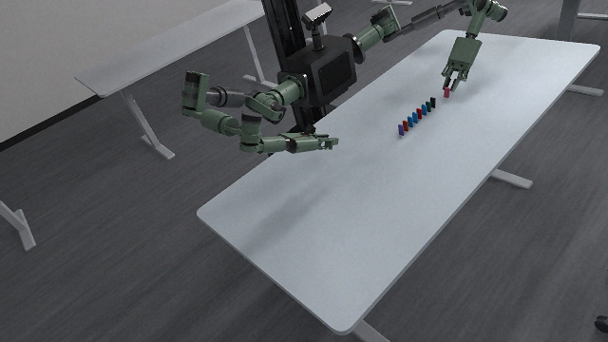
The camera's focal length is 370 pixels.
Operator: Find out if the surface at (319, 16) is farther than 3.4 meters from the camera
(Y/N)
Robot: N.
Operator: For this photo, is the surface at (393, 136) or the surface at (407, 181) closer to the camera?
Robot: surface at (407, 181)
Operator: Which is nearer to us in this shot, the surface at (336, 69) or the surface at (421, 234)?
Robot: surface at (421, 234)
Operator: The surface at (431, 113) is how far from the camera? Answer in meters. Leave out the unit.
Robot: 1.48
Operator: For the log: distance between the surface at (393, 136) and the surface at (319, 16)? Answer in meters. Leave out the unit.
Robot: 0.61
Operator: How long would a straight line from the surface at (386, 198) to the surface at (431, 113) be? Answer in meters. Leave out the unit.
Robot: 0.49
